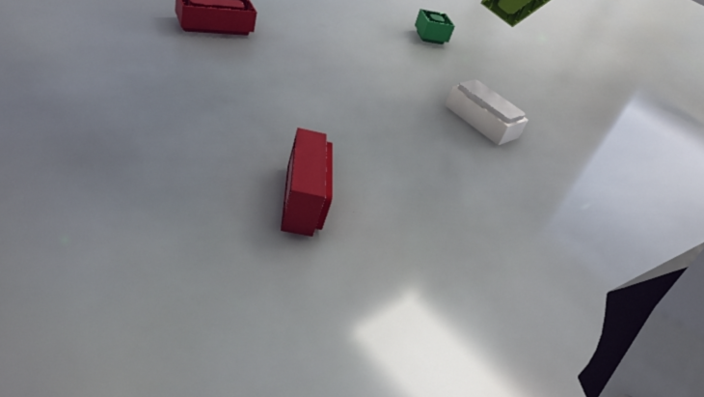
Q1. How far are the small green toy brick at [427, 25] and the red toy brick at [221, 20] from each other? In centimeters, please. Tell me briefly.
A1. The distance is about 22.0cm.

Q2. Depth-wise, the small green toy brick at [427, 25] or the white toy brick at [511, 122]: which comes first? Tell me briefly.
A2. The white toy brick is the nearer one.

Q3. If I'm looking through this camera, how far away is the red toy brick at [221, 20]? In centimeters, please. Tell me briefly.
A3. 48.1cm from the camera.

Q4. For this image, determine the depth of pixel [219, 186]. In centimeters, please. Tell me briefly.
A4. Estimated at 34.2cm.

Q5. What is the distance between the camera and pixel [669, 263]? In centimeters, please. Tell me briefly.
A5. The depth is 11.3cm.

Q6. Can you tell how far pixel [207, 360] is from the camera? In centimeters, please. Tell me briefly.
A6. It's 25.2cm away.

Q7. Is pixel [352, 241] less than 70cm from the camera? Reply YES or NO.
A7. YES

